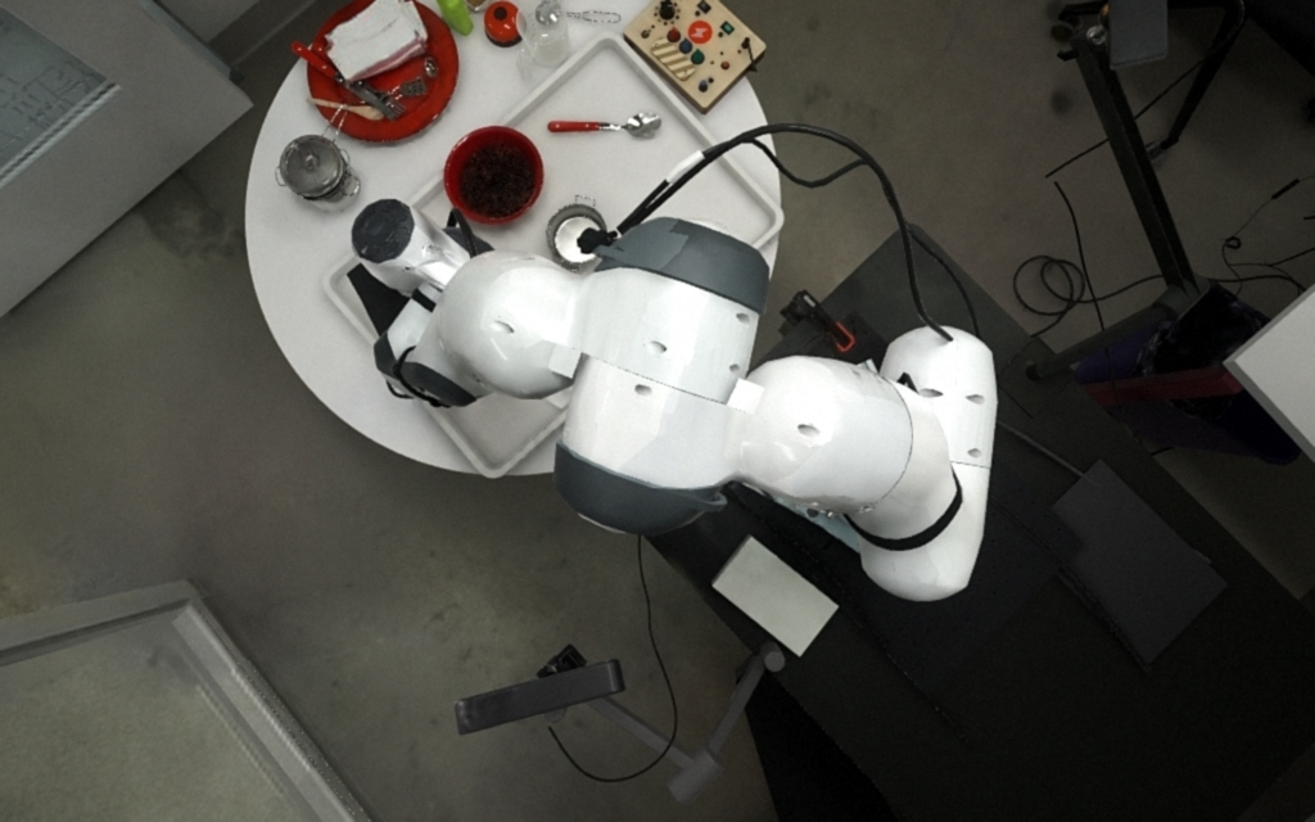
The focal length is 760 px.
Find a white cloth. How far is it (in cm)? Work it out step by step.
Pixel: (385, 41)
Opposite edges: (333, 61), (419, 15)
Span in pixels = √((419 − 333)² + (61 − 15)²) = 98 px
Real span ≈ 16.2 cm
Distance = focal length × real span ÷ span in pixels = 760 × 16.2 ÷ 98 = 125.6 cm
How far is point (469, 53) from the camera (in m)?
1.31
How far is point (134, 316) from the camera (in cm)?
205.3
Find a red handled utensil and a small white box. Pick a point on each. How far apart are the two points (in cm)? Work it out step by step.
Red handled utensil: pixel (355, 87), depth ≈ 129.0 cm
Small white box: pixel (763, 586), depth ≈ 103.8 cm
Difference in the image plane ≈ 102.1 cm
Depth difference = 129.0 − 103.8 = 25.2 cm
Total distance = √(difference in the image plane² + depth difference²) = √(102.1² + 25.2²) = 105.2 cm
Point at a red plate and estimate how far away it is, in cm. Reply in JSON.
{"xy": [439, 50], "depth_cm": 129.4}
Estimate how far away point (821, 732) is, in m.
1.83
